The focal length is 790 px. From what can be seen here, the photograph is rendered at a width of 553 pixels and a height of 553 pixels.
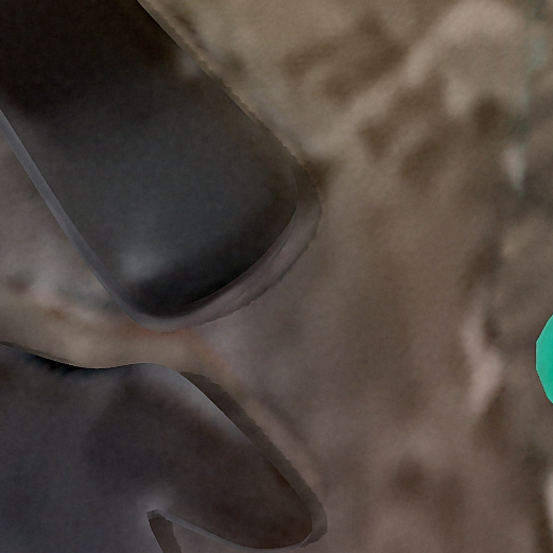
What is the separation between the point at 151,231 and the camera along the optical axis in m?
0.169

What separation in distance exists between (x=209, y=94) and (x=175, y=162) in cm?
2.3

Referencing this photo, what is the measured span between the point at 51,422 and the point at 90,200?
50mm

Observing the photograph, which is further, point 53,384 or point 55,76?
point 55,76

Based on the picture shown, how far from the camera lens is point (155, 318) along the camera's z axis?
0.165 m

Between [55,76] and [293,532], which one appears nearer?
[293,532]

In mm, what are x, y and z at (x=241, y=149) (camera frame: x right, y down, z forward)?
(-8, -30, 184)

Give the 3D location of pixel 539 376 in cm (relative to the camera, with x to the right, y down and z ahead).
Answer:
(5.5, 2.1, 16.6)

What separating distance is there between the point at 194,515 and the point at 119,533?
14 millimetres

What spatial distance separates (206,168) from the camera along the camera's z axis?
180 mm

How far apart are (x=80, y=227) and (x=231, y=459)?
0.192ft

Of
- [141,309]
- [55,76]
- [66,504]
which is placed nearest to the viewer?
[66,504]

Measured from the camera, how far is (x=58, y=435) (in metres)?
0.148

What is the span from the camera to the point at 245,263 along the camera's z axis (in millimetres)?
168

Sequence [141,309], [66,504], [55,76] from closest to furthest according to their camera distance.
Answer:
1. [66,504]
2. [141,309]
3. [55,76]

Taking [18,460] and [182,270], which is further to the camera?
[182,270]

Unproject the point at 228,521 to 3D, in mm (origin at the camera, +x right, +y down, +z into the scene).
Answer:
(-9, 45, 146)

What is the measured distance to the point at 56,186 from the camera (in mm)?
172

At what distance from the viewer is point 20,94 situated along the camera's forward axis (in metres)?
0.183

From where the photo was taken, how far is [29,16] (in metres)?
0.197

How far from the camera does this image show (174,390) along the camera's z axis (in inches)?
6.06

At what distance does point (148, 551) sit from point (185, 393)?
29 mm
